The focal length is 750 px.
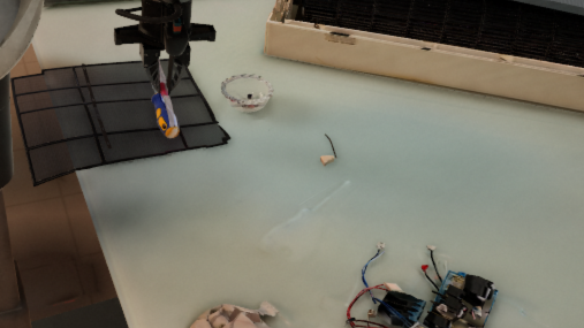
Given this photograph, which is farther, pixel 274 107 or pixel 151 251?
pixel 274 107

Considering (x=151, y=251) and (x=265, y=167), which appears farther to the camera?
(x=265, y=167)

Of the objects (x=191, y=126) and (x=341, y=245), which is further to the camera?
(x=191, y=126)

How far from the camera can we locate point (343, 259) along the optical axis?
3.369 feet

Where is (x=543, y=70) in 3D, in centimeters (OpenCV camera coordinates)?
(44.5, -16.6, 133.6)

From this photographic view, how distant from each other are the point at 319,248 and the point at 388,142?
0.286 metres

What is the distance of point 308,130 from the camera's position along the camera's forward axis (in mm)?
1251

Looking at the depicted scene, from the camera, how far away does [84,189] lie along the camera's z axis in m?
1.082

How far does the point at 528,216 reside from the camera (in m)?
1.136

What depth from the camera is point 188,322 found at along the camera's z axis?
916 mm

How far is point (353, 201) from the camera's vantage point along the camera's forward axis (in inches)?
44.16

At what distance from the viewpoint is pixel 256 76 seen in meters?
1.297

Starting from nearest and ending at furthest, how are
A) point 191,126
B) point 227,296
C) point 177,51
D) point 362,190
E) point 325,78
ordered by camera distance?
point 227,296, point 177,51, point 362,190, point 191,126, point 325,78

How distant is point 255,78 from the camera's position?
1.300m

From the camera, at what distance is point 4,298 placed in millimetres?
1081

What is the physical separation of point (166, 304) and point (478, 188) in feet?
1.728

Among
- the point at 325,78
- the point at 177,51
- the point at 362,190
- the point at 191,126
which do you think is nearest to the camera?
the point at 177,51

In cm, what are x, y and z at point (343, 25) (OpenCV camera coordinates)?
(10.1, -27.0, 146.0)

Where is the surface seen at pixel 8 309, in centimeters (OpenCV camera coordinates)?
(-41.6, 21.3, 109.8)

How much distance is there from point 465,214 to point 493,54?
14.29 inches

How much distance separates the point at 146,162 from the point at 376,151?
369 millimetres

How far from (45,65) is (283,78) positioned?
429 mm

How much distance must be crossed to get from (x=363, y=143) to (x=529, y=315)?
392mm
